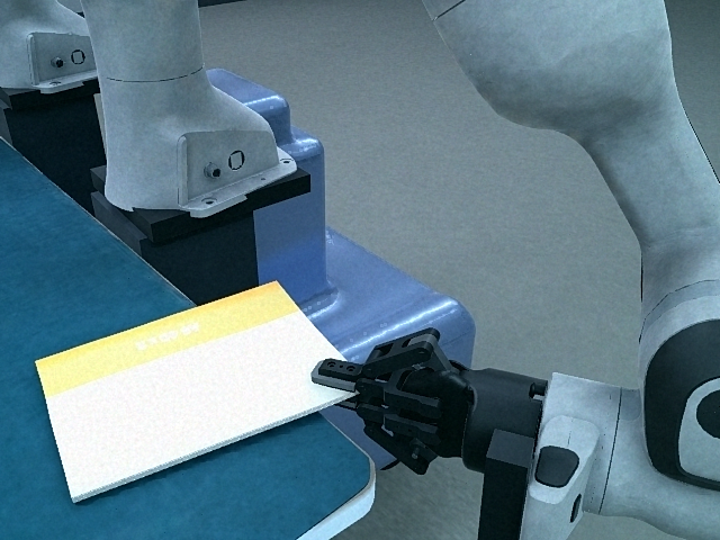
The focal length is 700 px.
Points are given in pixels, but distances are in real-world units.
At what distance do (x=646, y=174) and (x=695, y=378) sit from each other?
0.143m

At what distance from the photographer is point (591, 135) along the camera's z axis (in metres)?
0.436

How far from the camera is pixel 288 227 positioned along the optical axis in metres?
1.131

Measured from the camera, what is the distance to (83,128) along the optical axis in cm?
116.3

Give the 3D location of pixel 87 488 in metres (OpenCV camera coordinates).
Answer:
(-0.179, 0.143, 0.458)

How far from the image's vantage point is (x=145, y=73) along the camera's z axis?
692mm

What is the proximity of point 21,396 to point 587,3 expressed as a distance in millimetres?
479

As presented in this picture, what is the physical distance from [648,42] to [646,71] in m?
0.019

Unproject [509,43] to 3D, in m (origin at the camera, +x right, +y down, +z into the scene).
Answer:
(0.071, -0.109, 0.335)

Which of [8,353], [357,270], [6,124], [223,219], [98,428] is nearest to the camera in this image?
[98,428]

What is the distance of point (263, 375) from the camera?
54.7cm

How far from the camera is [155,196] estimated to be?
75.0 centimetres

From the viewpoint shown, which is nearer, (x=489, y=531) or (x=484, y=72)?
(x=484, y=72)

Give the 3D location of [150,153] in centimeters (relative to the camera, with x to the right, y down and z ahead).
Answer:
(-21.9, -12.2, 73.1)

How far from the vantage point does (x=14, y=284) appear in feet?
2.196

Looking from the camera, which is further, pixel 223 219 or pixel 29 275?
pixel 223 219

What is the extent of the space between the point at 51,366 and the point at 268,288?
0.191 meters

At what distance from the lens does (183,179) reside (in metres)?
0.741

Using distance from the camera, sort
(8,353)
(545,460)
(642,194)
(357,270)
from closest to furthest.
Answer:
(545,460)
(642,194)
(8,353)
(357,270)

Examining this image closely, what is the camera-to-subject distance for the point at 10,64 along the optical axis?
107.0cm

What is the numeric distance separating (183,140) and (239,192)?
9.1 cm

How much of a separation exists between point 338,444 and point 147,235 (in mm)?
362

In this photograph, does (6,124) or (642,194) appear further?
(6,124)
